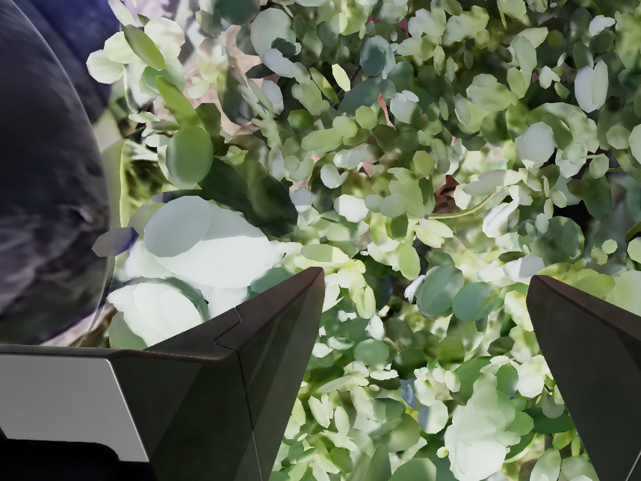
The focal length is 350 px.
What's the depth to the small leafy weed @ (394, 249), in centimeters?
Estimated at 12.3 cm.

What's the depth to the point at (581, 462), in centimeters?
Estimated at 9.9 cm.

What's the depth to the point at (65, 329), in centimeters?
Estimated at 20.5 cm.

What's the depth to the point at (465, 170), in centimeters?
Estimated at 17.1 cm.

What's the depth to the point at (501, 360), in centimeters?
Estimated at 11.2 cm.

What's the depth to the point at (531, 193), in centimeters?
Estimated at 11.2 cm.

